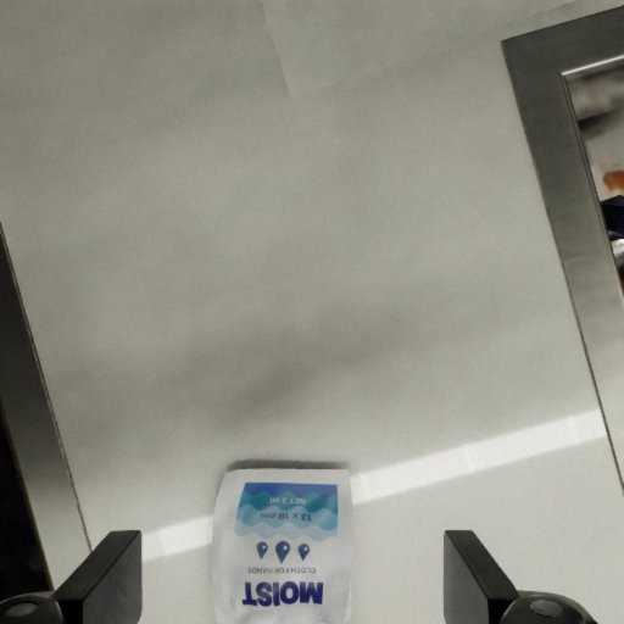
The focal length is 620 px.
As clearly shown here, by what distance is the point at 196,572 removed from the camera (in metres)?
0.214

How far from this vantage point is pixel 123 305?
8.44 inches

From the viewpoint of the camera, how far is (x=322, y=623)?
0.694 feet

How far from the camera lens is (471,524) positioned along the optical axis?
0.212 metres

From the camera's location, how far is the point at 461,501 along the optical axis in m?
0.212

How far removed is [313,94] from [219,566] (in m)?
0.164

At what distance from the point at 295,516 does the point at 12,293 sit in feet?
0.405

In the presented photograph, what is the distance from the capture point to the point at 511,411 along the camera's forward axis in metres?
0.211

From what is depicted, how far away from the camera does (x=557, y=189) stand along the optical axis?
0.688ft

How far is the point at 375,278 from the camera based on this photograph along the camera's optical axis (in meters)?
0.212

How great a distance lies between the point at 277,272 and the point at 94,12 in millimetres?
110

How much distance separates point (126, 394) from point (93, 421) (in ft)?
0.049

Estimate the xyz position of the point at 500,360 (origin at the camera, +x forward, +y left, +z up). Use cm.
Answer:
(21.1, -6.4, -1.6)

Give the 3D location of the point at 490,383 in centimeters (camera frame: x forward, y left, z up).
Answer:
(21.2, -6.1, -2.4)
